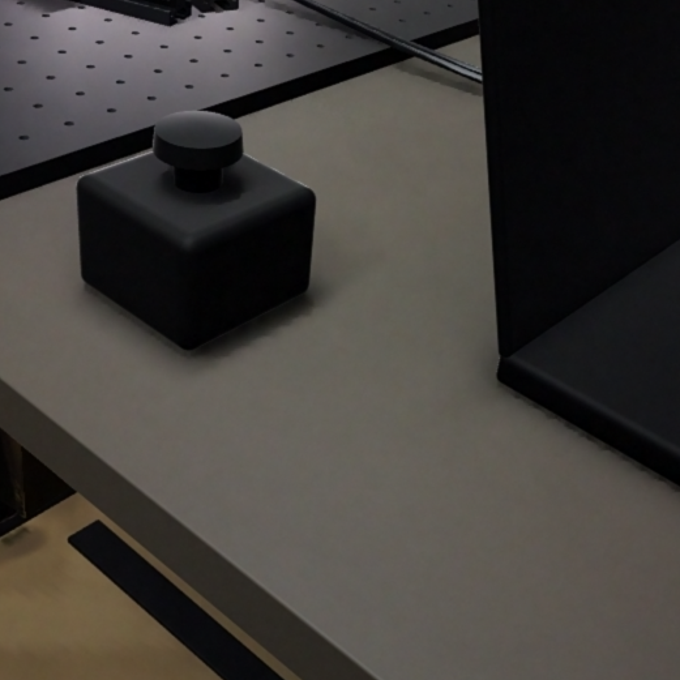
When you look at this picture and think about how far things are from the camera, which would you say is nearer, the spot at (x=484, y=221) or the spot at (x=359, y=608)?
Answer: Out of the spot at (x=484, y=221) and the spot at (x=359, y=608), closest to the camera is the spot at (x=359, y=608).
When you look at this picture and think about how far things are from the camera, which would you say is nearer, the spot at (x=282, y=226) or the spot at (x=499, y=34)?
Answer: Out of the spot at (x=282, y=226) and the spot at (x=499, y=34), closest to the camera is the spot at (x=499, y=34).
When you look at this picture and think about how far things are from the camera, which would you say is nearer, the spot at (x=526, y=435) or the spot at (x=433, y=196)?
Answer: Out of the spot at (x=526, y=435) and the spot at (x=433, y=196), closest to the camera is the spot at (x=526, y=435).
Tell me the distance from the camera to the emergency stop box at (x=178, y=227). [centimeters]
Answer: In this image, the depth of the emergency stop box at (x=178, y=227) is roughly 46.6 cm.
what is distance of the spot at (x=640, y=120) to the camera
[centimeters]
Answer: The spot at (x=640, y=120) is at a depth of 52.0 cm.
